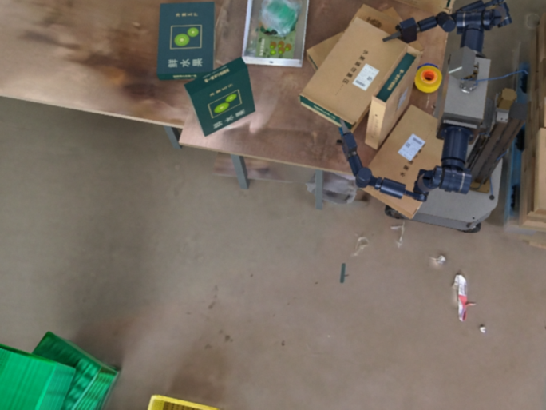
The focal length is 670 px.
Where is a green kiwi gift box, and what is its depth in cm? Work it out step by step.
Pixel: (198, 31)
Edges: (158, 40), (215, 41)
Span in pixels = √((215 − 158)² + (41 − 40)²) = 57 px
Real span ≈ 30.5 cm
Depth = focal length × real span / span in pixels = 670 × 30.5 / 57 = 358.5 cm
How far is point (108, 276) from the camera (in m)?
3.930
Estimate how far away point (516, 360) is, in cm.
372.0
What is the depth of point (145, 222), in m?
4.039
